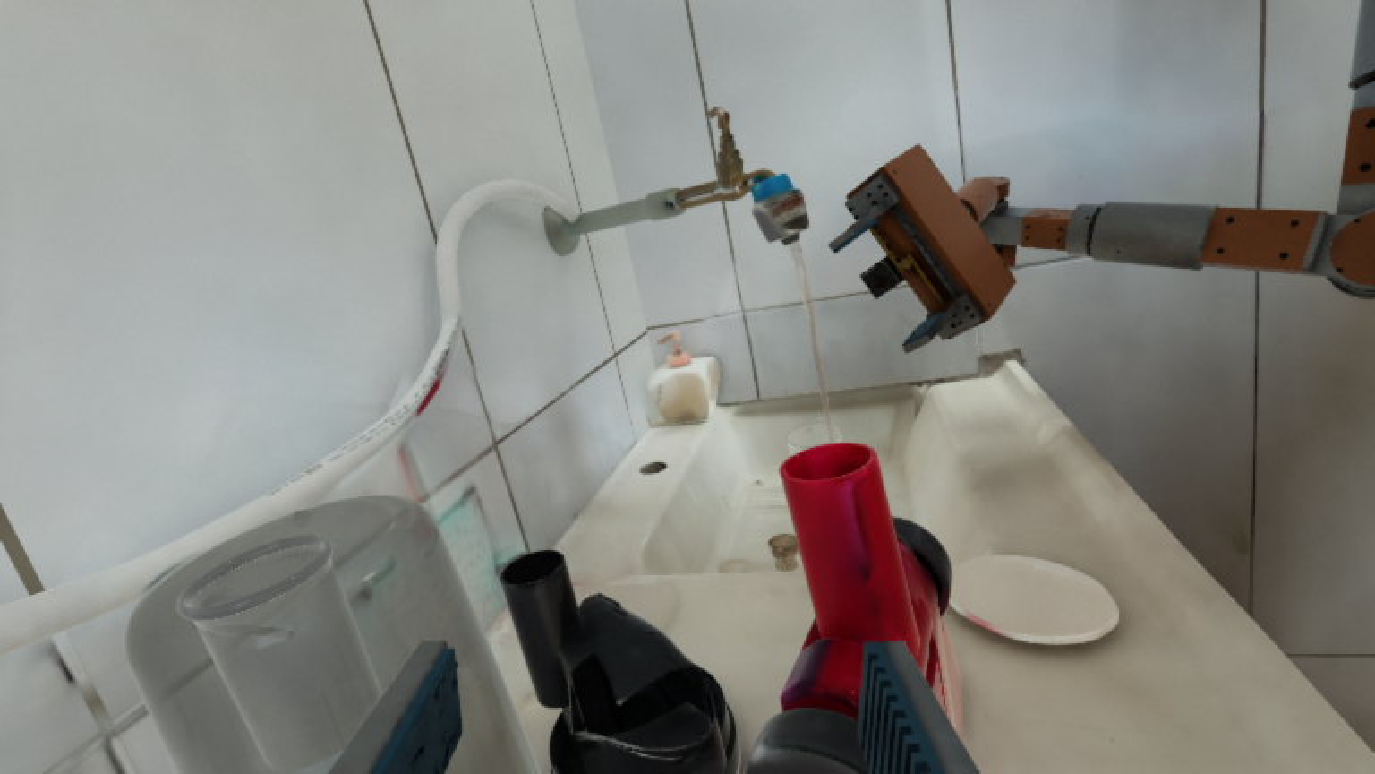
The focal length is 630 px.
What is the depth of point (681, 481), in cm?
73.4
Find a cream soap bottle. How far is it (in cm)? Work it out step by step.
Pixel: (693, 389)
Endpoints: (652, 396), (717, 386)
Apparent span = √((717 - 652)² + (396 - 386)²) = 66 px
Actual span ≈ 9.6 cm
Depth = focal length × actual span / apparent span = 630 × 9.6 / 66 = 91.6 cm
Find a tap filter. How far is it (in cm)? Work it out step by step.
Pixel: (777, 221)
Endpoints: (764, 179), (795, 239)
Apparent span = √((795 - 764)² + (239 - 179)²) = 68 px
Actual span ≈ 5.7 cm
Depth = focal length × actual span / apparent span = 630 × 5.7 / 68 = 52.8 cm
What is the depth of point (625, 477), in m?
0.751
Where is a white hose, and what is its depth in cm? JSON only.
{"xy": [108, 584], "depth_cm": 21.4}
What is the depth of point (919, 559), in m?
0.295
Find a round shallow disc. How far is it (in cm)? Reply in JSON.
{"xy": [983, 599], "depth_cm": 41.5}
